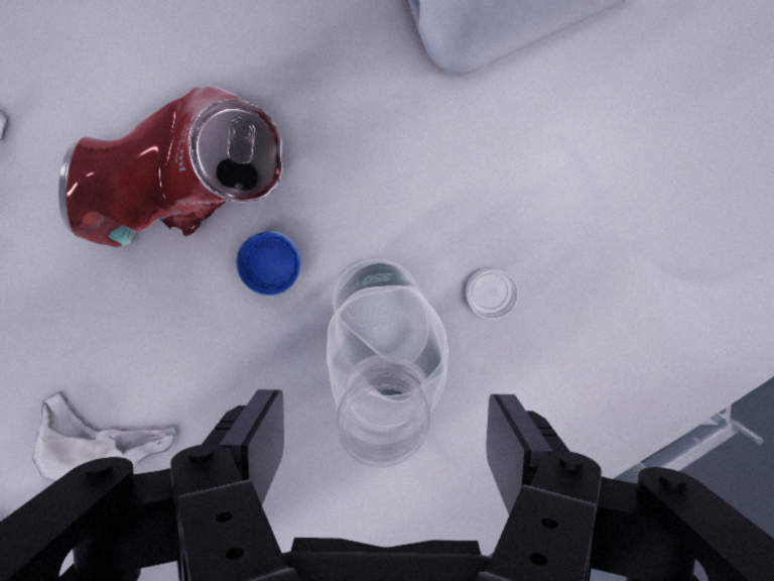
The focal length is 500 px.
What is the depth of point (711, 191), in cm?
31.5
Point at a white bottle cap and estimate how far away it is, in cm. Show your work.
Pixel: (487, 285)
Opposite edges: (473, 274), (510, 312)
Apparent size = √((510 - 473)² + (312 - 274)²) = 53 px
Real size ≈ 3.4 cm
Distance = focal length × real size / apparent size = 500 × 3.4 / 53 = 32.1 cm
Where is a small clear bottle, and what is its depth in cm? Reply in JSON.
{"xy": [385, 411], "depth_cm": 21.8}
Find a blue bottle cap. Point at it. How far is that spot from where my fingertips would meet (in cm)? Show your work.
Where the fingertips would meet: at (385, 423), depth ≈ 15.0 cm
Blue bottle cap: at (262, 259), depth ≈ 32.2 cm
Forward = object depth - fingertip depth = 32.2 - 15.0 = 17.2 cm
Right of the fingertips ≈ -8.0 cm
Down from the fingertips ≈ -6.0 cm
Total distance = √(forward² + right² + down²) = √(17.2² + (-8.0)² + (-6.0)²) = 19.9 cm
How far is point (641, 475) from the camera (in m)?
0.102
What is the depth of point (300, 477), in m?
0.352
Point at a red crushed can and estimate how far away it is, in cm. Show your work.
Pixel: (245, 149)
Opposite edges: (62, 220), (274, 123)
Apparent size = √((274 - 62)² + (220 - 123)²) = 233 px
Real size ≈ 12.4 cm
Distance = focal length × real size / apparent size = 500 × 12.4 / 233 = 26.6 cm
